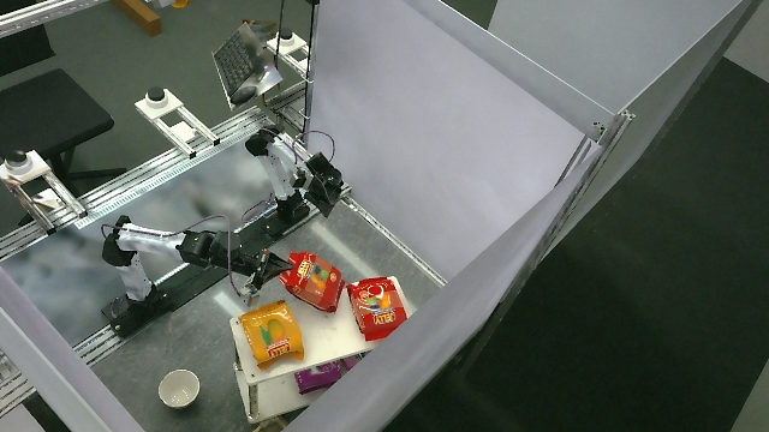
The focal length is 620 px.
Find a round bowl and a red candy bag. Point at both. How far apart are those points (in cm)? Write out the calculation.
Round bowl: pixel (171, 385), depth ≈ 188.4 cm
Red candy bag: pixel (327, 288), depth ≈ 172.3 cm
Difference in the image plane ≈ 58.5 cm
Depth difference = 188.4 - 172.3 = 16.1 cm
Distance = sqrt(difference in the image plane^2 + depth difference^2) = sqrt(58.5^2 + 16.1^2) = 60.7 cm
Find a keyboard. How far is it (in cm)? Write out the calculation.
Pixel: (242, 66)
Opposite edges: (218, 69), (249, 58)
Size in the image = sqrt((249 - 218)^2 + (69 - 58)^2) = 33 px
True size ≈ 12.3 cm
Depth = focal length * true size / size in the image = 620 * 12.3 / 33 = 231.1 cm
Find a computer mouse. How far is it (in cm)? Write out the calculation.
Pixel: (244, 93)
Opposite edges: (230, 101), (258, 88)
Size in the image = sqrt((258 - 230)^2 + (101 - 88)^2) = 31 px
True size ≈ 10.8 cm
Depth = focal length * true size / size in the image = 620 * 10.8 / 31 = 216.0 cm
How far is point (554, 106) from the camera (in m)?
1.702
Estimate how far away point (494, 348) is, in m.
3.034
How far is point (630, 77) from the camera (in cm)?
283.7
